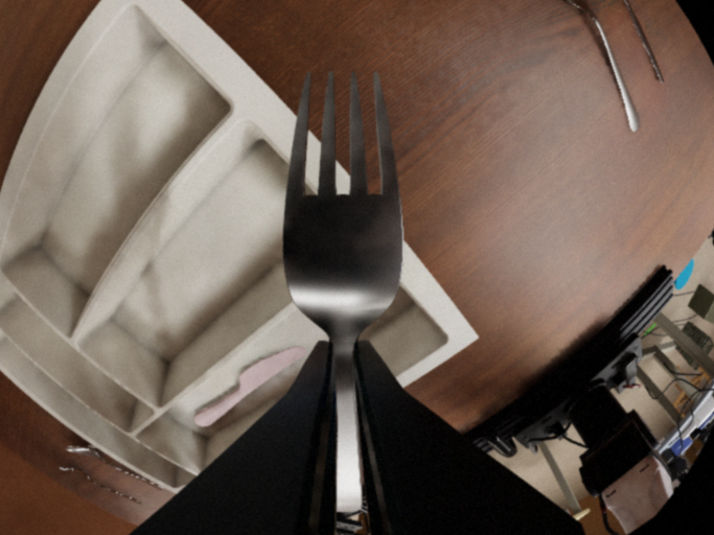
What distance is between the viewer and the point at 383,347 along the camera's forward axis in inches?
10.28

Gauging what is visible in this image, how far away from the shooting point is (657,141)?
8.68 inches

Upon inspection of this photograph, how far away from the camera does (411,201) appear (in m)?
0.229

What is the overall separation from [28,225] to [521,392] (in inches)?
21.55

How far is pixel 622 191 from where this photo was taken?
0.799ft

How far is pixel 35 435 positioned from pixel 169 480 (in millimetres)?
367

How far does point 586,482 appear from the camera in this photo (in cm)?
22.9

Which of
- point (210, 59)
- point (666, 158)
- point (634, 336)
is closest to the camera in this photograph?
point (210, 59)

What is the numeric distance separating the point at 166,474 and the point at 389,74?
499 millimetres

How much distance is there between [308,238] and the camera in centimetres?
7.0

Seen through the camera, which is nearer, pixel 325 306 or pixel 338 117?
pixel 325 306

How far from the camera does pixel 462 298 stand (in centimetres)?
27.5

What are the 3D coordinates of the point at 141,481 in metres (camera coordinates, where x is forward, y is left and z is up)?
(0.399, 0.377, -0.379)

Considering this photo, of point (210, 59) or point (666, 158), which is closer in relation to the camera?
point (210, 59)

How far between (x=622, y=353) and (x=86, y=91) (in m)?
0.551

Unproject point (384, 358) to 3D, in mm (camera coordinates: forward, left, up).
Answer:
(253, -22, -73)

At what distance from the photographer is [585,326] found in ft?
1.054
